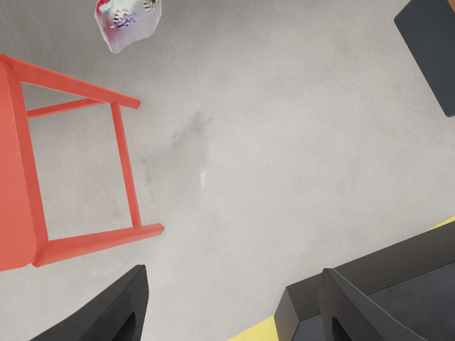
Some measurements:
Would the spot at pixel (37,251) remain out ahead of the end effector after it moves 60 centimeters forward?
no

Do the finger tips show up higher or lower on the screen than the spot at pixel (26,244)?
In the picture, the finger tips appear lower than the spot at pixel (26,244).

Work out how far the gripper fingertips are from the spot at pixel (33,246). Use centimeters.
It measures 43.6 centimeters.

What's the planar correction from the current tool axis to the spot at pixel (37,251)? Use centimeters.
To line the gripper up with the spot at pixel (37,251) in its own frame, it should move 27.6 centimeters to the left and 21.4 centimeters down.

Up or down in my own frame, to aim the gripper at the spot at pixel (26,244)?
Shift down.

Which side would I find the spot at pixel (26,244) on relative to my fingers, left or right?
Left, as far as I can tell.

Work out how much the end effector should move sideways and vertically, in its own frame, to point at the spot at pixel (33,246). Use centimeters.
The gripper should go 28.0 centimeters to the left and 20.6 centimeters down.

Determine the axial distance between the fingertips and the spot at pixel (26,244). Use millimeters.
265 millimeters ahead.

